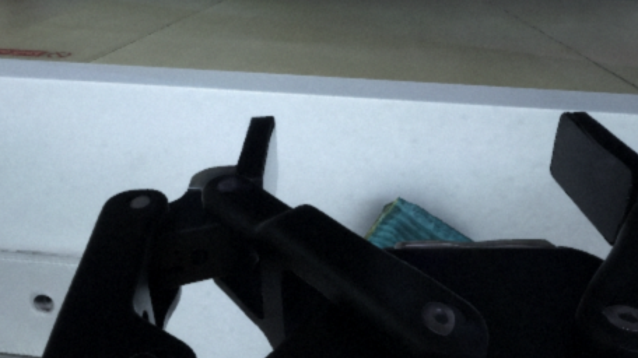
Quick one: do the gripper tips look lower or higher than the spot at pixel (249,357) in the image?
Higher.

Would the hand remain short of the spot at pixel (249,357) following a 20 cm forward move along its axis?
No.

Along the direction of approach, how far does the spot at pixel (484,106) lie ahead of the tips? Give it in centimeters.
15.2 cm.

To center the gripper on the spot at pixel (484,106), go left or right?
Right.

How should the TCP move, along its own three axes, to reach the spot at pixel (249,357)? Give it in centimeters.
7.6 cm left, 29.2 cm down and 15.1 cm forward.

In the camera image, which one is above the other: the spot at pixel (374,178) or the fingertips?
The fingertips.

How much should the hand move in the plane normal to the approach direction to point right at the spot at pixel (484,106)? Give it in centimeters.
8.3 cm right and 5.9 cm down.

